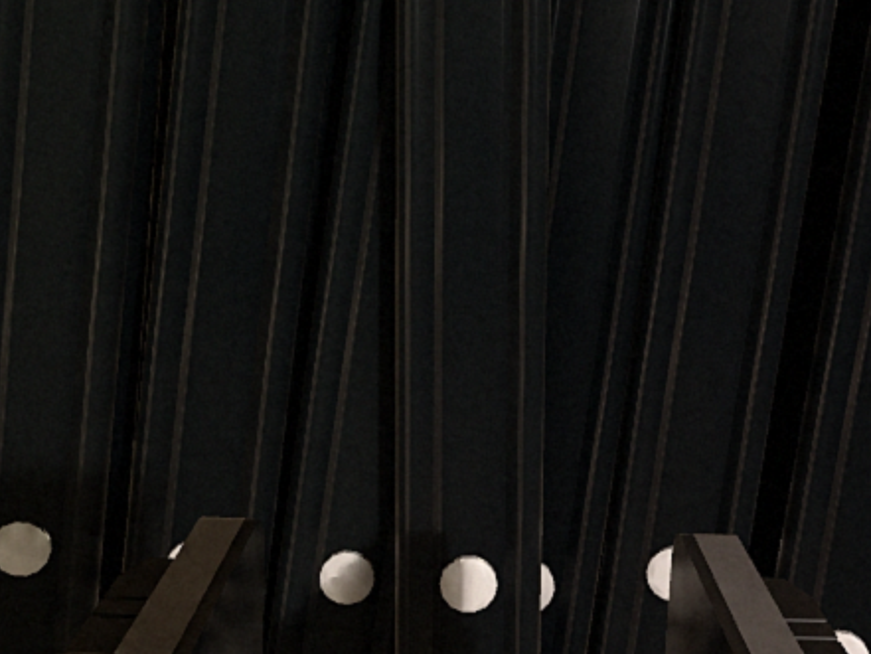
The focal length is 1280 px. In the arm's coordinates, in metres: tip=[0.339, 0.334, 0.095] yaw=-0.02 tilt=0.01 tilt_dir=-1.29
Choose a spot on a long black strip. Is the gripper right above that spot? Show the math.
Long black strip: at (480, 159)
Where the gripper would land: (470, 407)
Gap right in the picture ≈ 0.000 m
Gap up in the picture ≈ 0.045 m
Picture right, in the arm's axes = (cos(yaw), sin(yaw)) = (cos(-0.02), sin(-0.02)) = (1.000, -0.020)
Picture up, in the arm's axes = (-sin(yaw), cos(yaw)) = (0.020, 1.000)
Move = gap right * picture right + gap up * picture up = 0.000 * (1.000, -0.020) + 0.045 * (0.020, 1.000) = (0.001, 0.045) m
Goal = tip + move = (0.339, 0.334) + (0.001, 0.045) = (0.340, 0.379) m
Distance to move = sqrt(0.001^2 + 0.045^2) = 0.045 m
Lined up (within 0.02 m)? 0.045 >= 0.02, so no
